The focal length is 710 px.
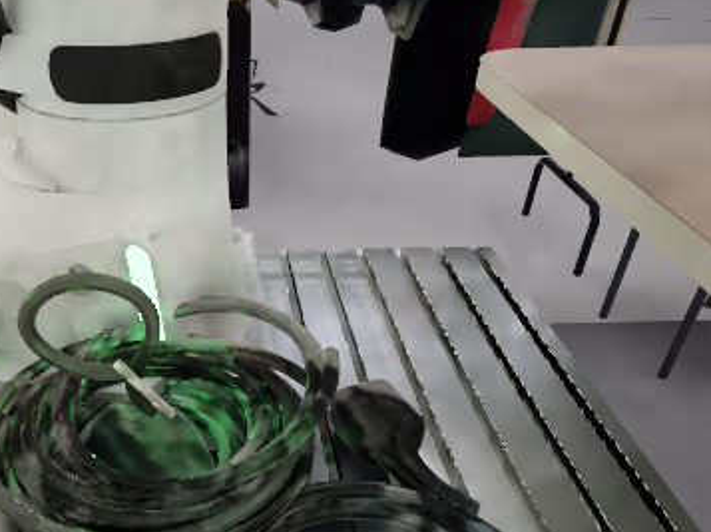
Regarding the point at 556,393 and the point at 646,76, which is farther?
the point at 646,76

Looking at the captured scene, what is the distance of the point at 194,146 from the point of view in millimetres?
363

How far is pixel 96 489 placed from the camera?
275 millimetres

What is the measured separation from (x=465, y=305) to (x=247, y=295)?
148 millimetres

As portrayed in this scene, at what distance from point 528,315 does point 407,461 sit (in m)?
0.20

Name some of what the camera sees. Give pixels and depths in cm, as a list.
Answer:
- coiled cables (14, 507): 26.5 cm

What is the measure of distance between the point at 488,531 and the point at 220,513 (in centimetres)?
11.5

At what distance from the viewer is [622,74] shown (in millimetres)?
534

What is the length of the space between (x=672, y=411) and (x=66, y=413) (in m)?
1.63

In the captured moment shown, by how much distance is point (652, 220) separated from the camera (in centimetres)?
35.5

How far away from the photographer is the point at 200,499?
289 mm

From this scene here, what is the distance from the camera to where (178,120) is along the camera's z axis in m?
0.35

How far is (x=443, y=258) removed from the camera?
22.89 inches

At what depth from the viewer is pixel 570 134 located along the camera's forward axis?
427mm

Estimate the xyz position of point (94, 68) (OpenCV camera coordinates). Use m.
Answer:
(-0.118, -0.087, 0.321)

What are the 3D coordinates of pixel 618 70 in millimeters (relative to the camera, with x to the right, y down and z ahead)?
(164, -121, 542)
